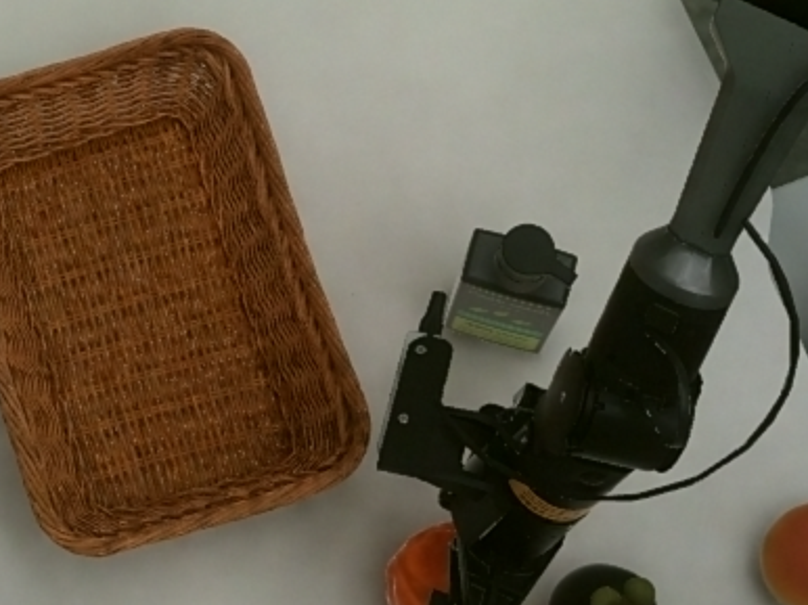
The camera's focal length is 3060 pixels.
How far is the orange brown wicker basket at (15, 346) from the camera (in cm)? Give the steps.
Real span ≈ 29.8 cm
Edges: (71, 58), (221, 525)
Span in pixels = sqrt((221 - 71)^2 + (525 - 58)^2) = 490 px
Distance = focal length * real span / span in pixels = 3060 * 29.8 / 490 = 186.1 cm
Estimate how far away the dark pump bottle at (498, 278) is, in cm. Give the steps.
Real span ≈ 6.4 cm
Edges: (460, 266), (567, 302)
Span in pixels = sqrt((567 - 460)^2 + (302 - 266)^2) = 113 px
Distance = focal length * real span / span in pixels = 3060 * 6.4 / 113 = 173.3 cm
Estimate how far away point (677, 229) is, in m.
1.518
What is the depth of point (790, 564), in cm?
178.6
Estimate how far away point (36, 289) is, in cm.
184.8
